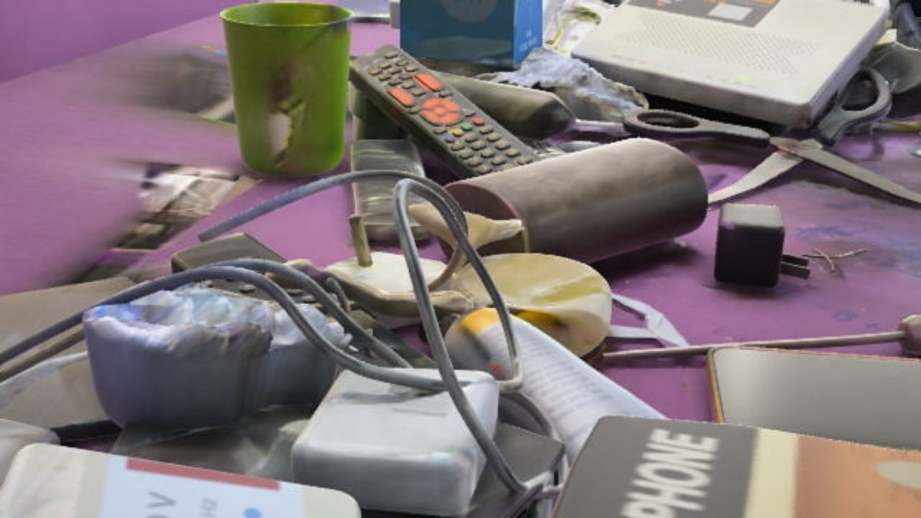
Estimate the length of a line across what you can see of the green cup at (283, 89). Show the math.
True size ≈ 6.6 cm
Opposite edges: (232, 89), (347, 89)
Size in pixels = 347 - 232 = 115 px
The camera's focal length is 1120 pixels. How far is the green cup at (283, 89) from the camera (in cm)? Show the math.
Depth = focal length × true size / size in pixels = 1120 × 6.6 / 115 = 64.3 cm
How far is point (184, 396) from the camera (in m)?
0.327
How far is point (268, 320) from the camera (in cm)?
34.5
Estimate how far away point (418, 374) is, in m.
0.329
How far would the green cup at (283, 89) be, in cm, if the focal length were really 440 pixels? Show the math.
Depth = focal length × true size / size in pixels = 440 × 6.6 / 115 = 25.3 cm
